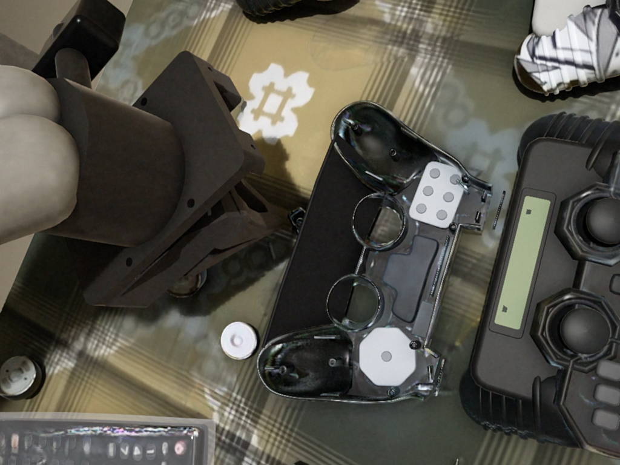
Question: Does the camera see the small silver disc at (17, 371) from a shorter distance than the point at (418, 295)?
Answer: no

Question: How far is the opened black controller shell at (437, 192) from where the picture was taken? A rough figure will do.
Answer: Close to 30 cm.

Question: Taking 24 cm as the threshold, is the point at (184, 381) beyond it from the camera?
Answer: yes

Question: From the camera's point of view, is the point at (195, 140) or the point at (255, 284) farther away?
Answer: I think the point at (255, 284).

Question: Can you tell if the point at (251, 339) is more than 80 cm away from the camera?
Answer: no

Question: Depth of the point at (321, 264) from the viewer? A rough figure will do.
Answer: The camera is 30 cm from the point at (321, 264).

